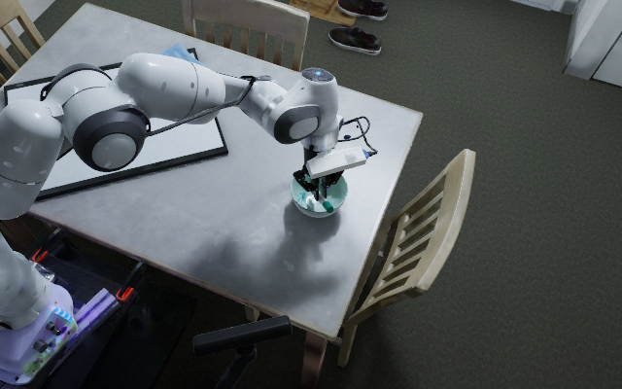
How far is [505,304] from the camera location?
6.939 feet

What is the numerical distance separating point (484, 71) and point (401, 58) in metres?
0.44

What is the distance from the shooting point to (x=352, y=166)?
119.7 centimetres

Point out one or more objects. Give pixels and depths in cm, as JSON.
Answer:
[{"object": "trainer", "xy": [356, 34], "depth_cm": 276.8}, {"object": "chair", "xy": [446, 238], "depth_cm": 124.7}]

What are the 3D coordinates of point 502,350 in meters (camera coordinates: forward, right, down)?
(2.017, 0.727, 0.591)

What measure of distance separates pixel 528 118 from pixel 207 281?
1973 millimetres

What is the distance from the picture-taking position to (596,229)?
7.606 feet

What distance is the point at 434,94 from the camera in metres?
2.70

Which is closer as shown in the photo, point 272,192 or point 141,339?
point 141,339

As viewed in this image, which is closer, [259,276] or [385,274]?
[259,276]

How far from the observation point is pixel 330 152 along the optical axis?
3.939 ft

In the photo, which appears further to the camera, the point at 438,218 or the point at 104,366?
the point at 438,218

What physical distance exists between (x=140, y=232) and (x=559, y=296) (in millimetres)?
1662

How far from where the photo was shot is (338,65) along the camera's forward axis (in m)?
2.78

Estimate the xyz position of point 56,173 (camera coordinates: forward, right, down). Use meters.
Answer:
(1.441, -0.688, -0.057)

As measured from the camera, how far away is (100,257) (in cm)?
215.0

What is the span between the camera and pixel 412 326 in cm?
205.3

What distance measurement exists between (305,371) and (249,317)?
0.38 metres
